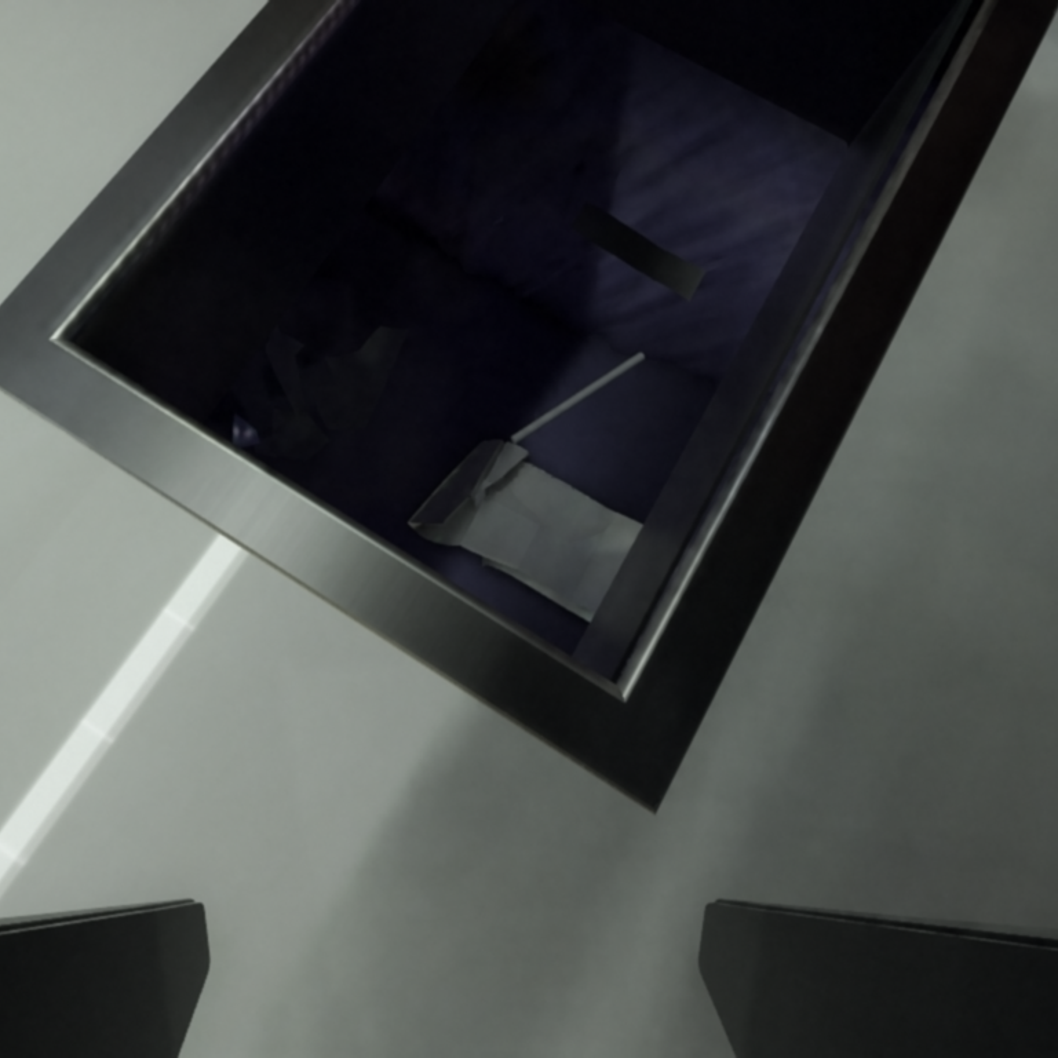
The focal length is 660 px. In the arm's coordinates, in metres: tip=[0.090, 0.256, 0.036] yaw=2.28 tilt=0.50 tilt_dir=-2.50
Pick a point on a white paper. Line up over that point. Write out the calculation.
White paper: at (496, 504)
Spot straight below the gripper: (440, 855)
Error right in the image: about 0.060 m
Error up in the image: about 0.168 m
Image right, in the arm's axes = (cos(yaw), sin(yaw)) = (cos(2.28), sin(2.28)) = (-0.651, 0.759)
Image up, in the arm's axes = (-sin(yaw), cos(yaw)) = (-0.759, -0.651)
Move = error right * image right + error up * image up = 0.060 * (-0.651, 0.759) + 0.168 * (-0.759, -0.651) = (-0.167, -0.064) m
Target = tip + move = (0.090, 0.256) + (-0.167, -0.064) = (-0.077, 0.192) m
Distance to move = sqrt((-0.167)^2 + (-0.064)^2) = 0.179 m
Lined up before moving (within 0.02 m)? 0.179 >= 0.02, so no
